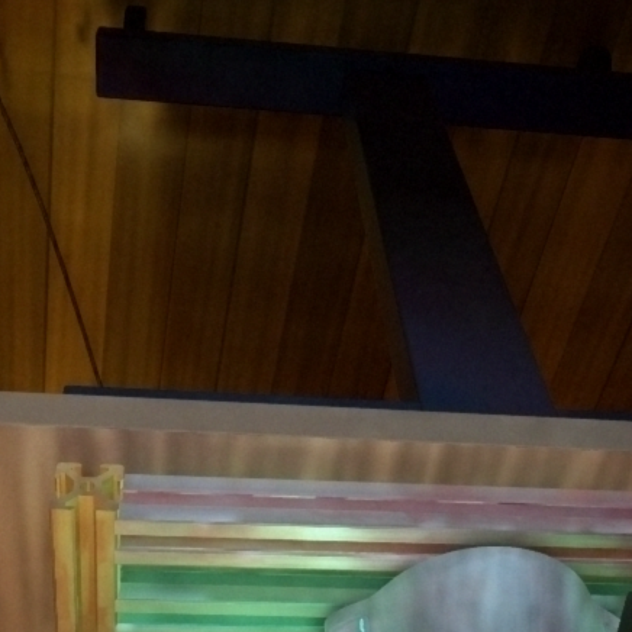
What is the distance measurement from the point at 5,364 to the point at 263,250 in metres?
0.42

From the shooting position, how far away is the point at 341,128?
133.1 cm

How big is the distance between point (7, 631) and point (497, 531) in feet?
1.07

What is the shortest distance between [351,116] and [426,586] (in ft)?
1.92

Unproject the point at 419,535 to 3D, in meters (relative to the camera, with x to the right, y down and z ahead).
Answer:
(0.060, 0.126, 0.597)

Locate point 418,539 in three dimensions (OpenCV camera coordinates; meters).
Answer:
(0.059, 0.129, 0.599)

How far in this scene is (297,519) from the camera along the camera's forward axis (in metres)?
0.59

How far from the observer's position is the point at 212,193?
1.37 metres

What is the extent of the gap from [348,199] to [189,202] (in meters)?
0.21

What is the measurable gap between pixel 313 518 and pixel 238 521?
43 mm

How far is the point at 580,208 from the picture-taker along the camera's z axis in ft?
4.63

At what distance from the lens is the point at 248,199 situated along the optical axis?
1380 mm

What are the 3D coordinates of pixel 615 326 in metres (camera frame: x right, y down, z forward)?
(0.434, 0.016, 1.524)

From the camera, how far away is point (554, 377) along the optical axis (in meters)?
1.57

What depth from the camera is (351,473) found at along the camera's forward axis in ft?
2.03

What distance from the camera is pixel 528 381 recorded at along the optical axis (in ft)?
2.28

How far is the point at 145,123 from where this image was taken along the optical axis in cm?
131.5

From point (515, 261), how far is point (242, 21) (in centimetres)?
49.6
